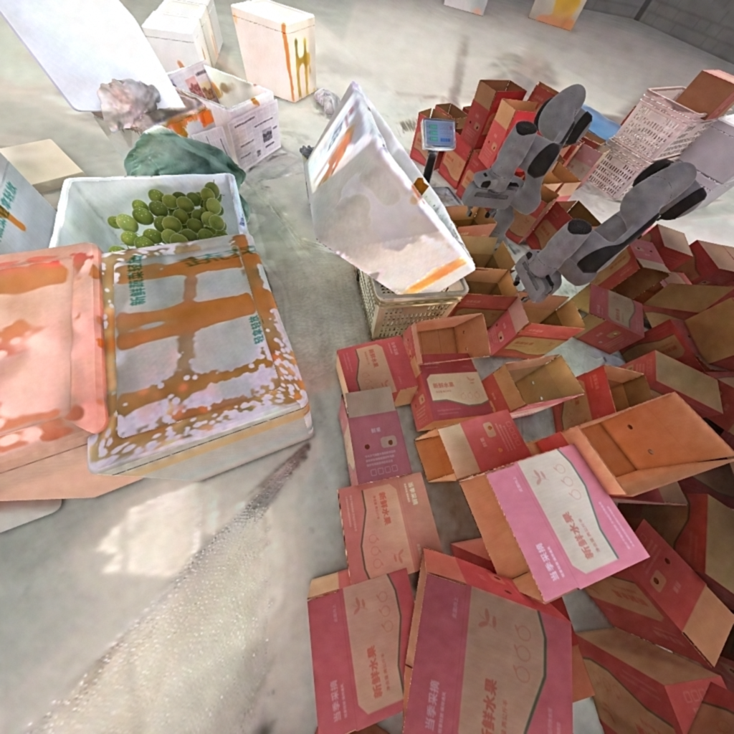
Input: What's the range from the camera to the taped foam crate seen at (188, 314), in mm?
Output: 680 millimeters
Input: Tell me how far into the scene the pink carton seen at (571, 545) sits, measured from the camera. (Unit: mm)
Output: 550 millimeters
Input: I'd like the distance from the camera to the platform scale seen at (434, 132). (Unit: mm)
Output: 1566 millimeters
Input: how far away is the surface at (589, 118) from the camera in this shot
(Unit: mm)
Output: 990 millimeters
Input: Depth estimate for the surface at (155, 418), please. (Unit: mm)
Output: 551 millimeters
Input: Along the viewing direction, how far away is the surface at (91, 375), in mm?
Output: 555 millimeters
